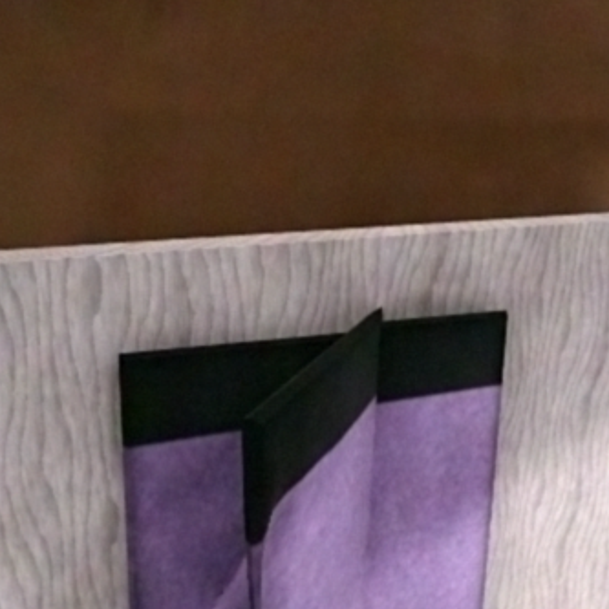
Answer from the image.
Find the depth of the spot at [421, 600]. Use centimetres.
Answer:
18.7
Is the spot at [352, 68] nearer to the point the photo was taken from than the spot at [536, 244]? Answer yes or no.
Answer:
no
What's the distance from my viewpoint to the spot at [255, 337], in centimetres?
Answer:
14.7
